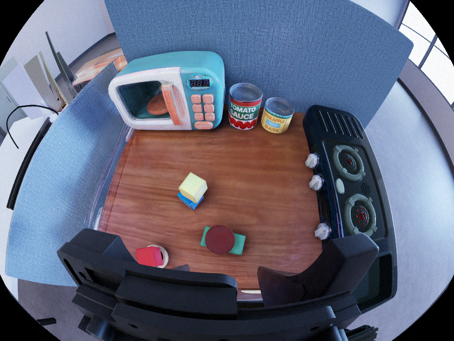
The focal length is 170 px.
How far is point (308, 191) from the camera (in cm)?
30.5
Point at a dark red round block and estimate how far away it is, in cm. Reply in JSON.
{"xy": [222, 238], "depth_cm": 22.1}
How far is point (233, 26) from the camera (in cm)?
24.0
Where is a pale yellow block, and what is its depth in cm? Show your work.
Pixel: (192, 183)
Opposite edges: (183, 180), (203, 194)
Apparent span = √((203 - 183)² + (194 - 180)²) = 24 px
True span ≈ 3.7 cm
Depth = focal length × true span / apparent span = 170 × 3.7 / 24 = 26.2 cm
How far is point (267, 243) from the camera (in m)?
0.260
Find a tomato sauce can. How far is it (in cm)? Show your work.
Pixel: (240, 110)
Opposite edges: (228, 106), (260, 106)
Apparent span = 260 - 228 = 32 px
True span ≈ 6.4 cm
Depth = focal length × true span / apparent span = 170 × 6.4 / 32 = 34.0 cm
